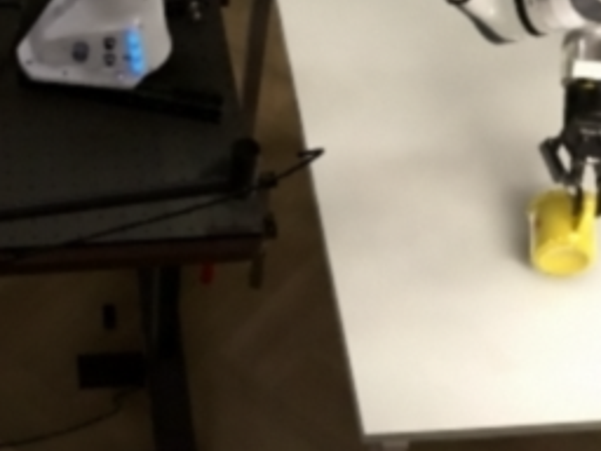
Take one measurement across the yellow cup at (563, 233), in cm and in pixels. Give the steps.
Real size ≈ 8.6 cm
Edges: (530, 233), (595, 233)
Apparent size = 595 − 530 = 65 px
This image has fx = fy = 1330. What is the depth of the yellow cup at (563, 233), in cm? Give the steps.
Depth = focal length × real size ÷ apparent size = 1330 × 8.6 ÷ 65 = 176.0 cm
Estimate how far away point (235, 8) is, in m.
3.227
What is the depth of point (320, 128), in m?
1.983
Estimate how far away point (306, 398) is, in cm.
257.5
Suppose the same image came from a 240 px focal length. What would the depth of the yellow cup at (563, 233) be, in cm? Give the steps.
Depth = focal length × real size ÷ apparent size = 240 × 8.6 ÷ 65 = 31.8 cm
